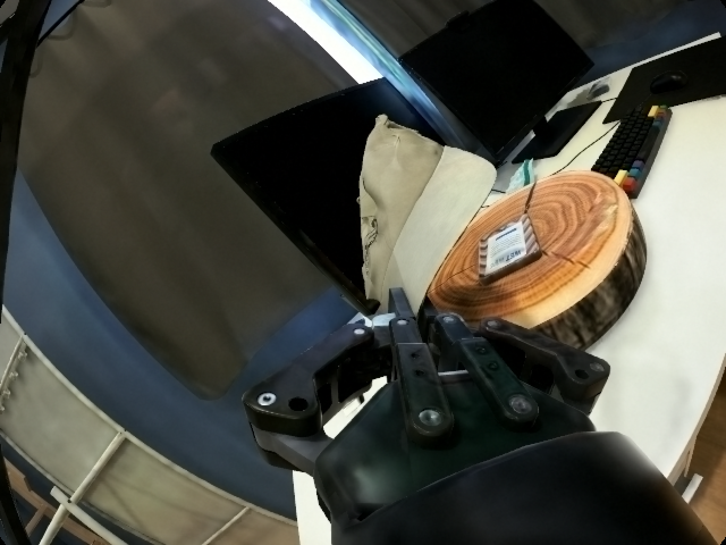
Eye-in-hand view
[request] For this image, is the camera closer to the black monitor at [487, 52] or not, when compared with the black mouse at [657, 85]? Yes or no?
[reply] No
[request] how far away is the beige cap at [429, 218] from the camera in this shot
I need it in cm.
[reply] 16.6 cm
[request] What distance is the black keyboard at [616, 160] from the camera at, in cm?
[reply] 35.1 cm
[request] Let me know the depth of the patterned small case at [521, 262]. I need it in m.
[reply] 0.305 m
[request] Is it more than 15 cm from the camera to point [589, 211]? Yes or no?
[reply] Yes
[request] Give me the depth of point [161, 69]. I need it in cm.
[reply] 57.6 cm
